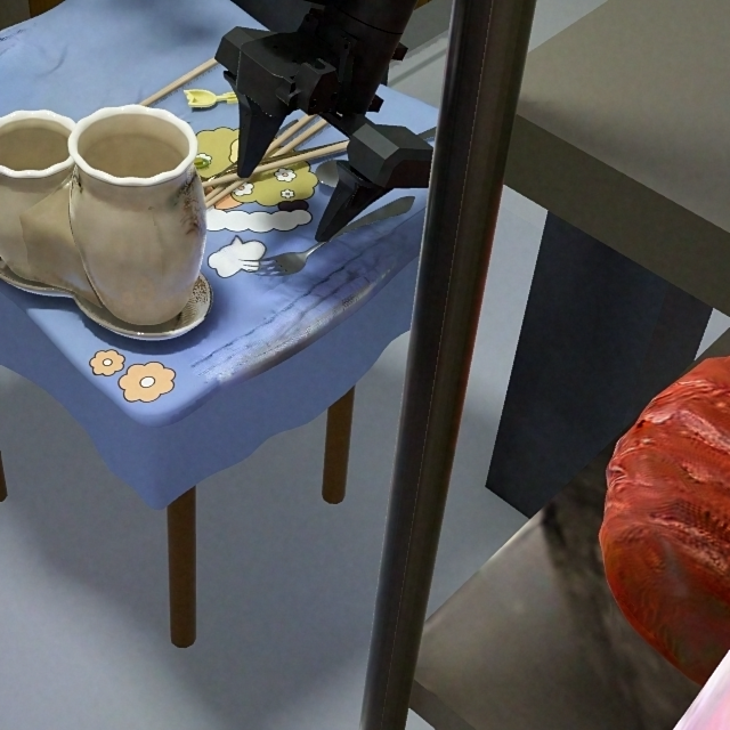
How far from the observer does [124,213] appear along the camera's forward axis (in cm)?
92.1

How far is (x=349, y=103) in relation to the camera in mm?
941

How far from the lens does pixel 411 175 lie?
0.923 m

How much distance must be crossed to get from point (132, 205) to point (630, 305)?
0.559m

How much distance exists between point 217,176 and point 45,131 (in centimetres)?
17.8

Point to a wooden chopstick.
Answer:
(337,146)

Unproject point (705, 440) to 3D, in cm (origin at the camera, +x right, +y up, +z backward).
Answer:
(23.7, -5.3, -94.5)

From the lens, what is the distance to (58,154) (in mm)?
1031

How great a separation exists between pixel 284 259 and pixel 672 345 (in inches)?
18.57

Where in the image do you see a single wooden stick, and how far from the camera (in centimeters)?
[215,63], 126.5 centimeters

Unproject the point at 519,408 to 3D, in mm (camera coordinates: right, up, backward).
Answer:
(170, -48, -1495)

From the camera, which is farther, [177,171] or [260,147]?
[260,147]

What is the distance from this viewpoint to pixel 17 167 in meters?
1.037

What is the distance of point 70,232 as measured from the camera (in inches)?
37.85

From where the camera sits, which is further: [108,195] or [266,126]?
[266,126]

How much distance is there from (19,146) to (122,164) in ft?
0.290

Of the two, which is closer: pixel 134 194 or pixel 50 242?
pixel 134 194

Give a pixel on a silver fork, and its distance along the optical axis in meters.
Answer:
[299, 260], 1.093 meters

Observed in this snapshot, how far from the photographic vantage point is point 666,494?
3.002ft

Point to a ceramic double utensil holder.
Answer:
[146, 244]

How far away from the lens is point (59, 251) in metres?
0.982
